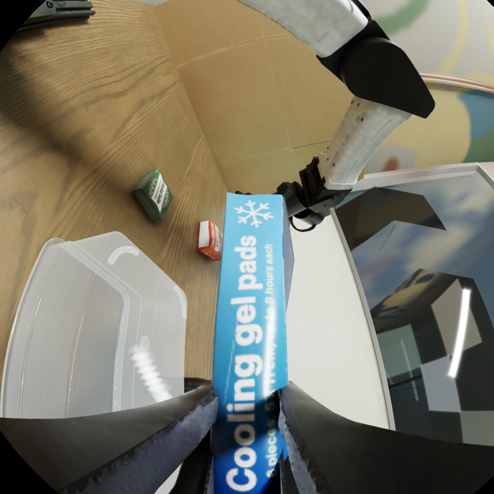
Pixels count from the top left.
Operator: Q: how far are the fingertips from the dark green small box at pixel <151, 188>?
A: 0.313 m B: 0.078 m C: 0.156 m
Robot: A
